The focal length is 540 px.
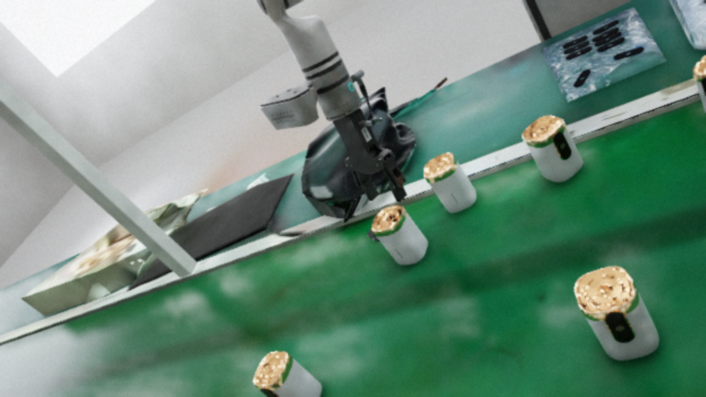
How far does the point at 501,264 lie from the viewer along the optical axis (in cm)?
67.7

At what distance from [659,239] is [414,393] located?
0.312 meters

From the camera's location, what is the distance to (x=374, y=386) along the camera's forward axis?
651 millimetres

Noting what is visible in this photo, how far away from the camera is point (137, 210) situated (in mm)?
1098

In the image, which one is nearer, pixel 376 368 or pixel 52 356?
pixel 376 368

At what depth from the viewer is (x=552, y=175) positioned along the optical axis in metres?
0.720

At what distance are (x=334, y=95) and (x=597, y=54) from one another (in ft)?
1.473

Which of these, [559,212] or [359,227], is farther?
[359,227]

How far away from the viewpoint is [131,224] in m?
1.089

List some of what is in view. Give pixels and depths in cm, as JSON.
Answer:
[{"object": "clear plastic sheet", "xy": [629, 25], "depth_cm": 87.7}, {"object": "white canister", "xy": [451, 179], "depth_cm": 76.6}]

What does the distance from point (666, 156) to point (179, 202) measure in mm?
1033

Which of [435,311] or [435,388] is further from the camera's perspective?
[435,311]

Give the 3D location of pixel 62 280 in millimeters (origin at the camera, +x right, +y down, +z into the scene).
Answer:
(-752, 213, 1398)

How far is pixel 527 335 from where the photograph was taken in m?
0.579

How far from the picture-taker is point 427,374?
618 mm

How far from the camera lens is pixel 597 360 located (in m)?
0.515

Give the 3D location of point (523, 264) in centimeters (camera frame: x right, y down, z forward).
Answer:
(20.7, 8.0, 65.6)

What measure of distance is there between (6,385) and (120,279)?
393 mm
